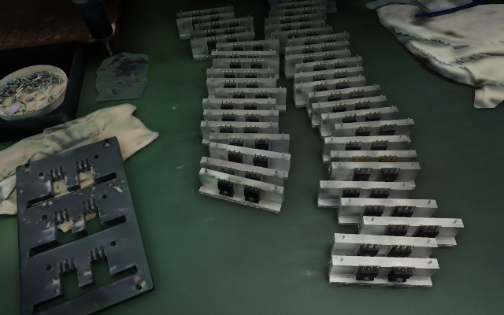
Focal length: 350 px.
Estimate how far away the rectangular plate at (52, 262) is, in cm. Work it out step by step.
True size ~ 12.0 cm
Edges: (18, 247), (137, 217)
Apparent size = sqrt((137 - 18)**2 + (247 - 217)**2) = 123 px
Distance = focal length * true size / apparent size = 350 * 12.0 / 123 = 34.1 cm
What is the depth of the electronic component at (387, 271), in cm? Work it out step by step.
True size ~ 9.6 cm
Edges: (328, 269), (434, 273)
Apparent size = sqrt((434 - 328)**2 + (273 - 269)**2) = 106 px
Distance = focal length * true size / apparent size = 350 * 9.6 / 106 = 31.7 cm
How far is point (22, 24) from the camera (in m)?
0.58
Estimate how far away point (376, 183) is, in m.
0.37
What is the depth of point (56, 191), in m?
0.40
